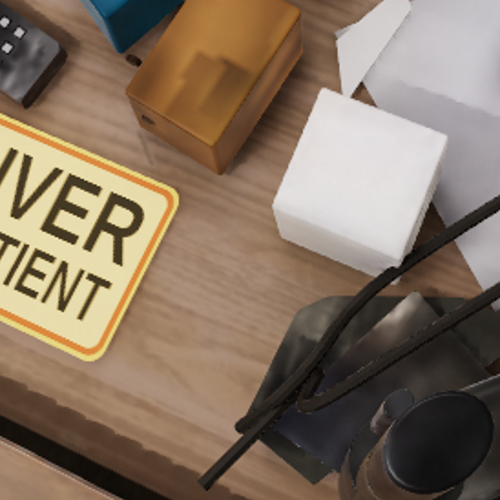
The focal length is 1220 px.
will need to grip the white box @ (345, 212), how wide is it
I need it in mm. Tell me briefly. Approximately 67 millimetres.
